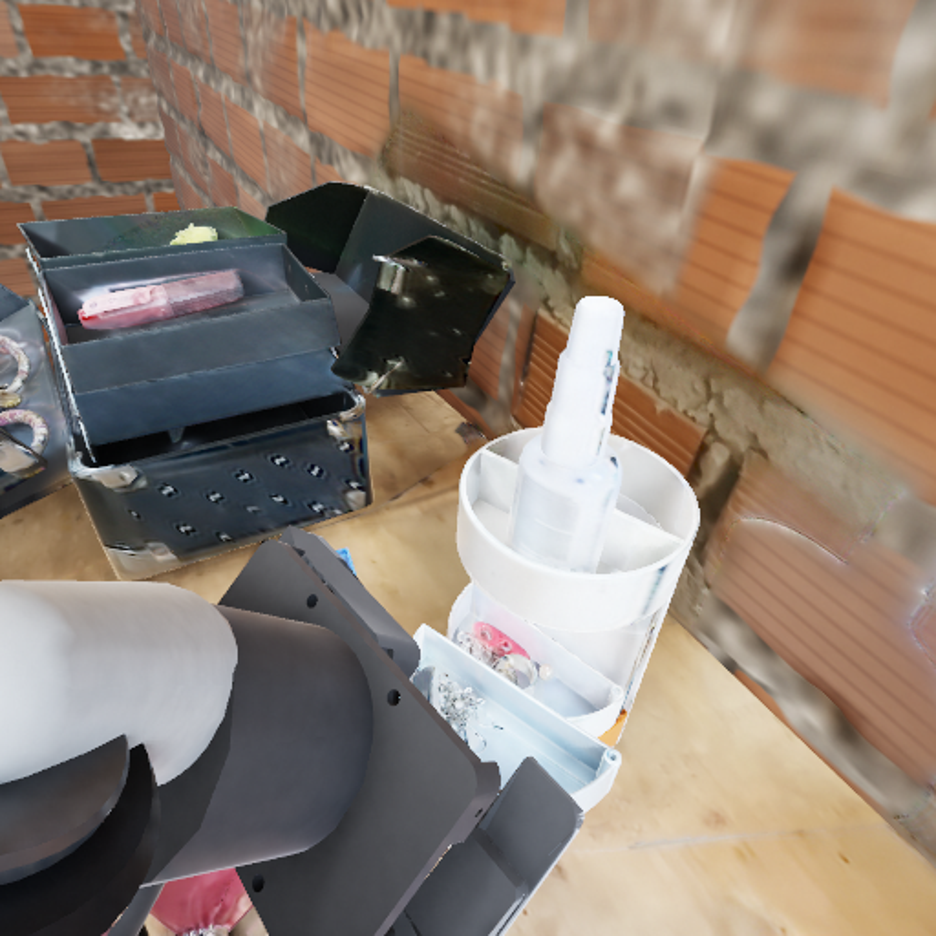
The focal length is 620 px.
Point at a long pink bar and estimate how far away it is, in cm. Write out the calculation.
Position in the image: (174, 298)
Edge pixels: (138, 287), (145, 323)
Apparent size = √((145 − 138)² + (323 − 287)²) = 37 px
Actual size ≈ 2.3 cm
Depth = focal length × actual size ÷ apparent size = 620 × 2.3 ÷ 37 = 38.5 cm
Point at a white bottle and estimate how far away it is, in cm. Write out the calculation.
Position in the image: (574, 487)
Edge pixels: (522, 452), (621, 470)
Apparent size = √((621 − 522)² + (470 − 452)²) = 101 px
Actual size ≈ 3.6 cm
Depth = focal length × actual size ÷ apparent size = 620 × 3.6 ÷ 101 = 22.1 cm
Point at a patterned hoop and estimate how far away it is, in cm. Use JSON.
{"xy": [26, 419], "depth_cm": 37.3}
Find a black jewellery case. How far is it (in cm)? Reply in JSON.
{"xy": [176, 439], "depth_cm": 52.2}
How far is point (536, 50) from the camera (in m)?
0.383
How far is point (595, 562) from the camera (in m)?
0.241
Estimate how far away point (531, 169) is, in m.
0.420
